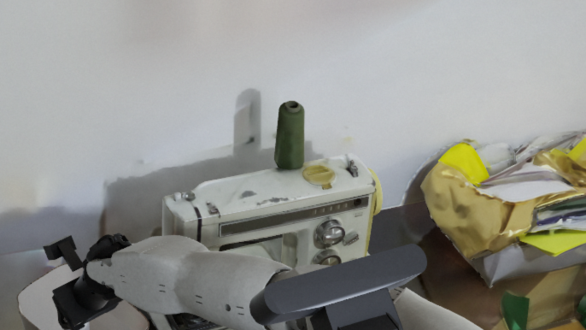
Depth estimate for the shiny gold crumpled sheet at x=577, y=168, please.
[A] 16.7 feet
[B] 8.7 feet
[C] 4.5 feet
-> B
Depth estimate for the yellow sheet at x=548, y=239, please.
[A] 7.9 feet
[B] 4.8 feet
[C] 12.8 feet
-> A
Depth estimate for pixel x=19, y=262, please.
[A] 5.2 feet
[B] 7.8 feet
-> B
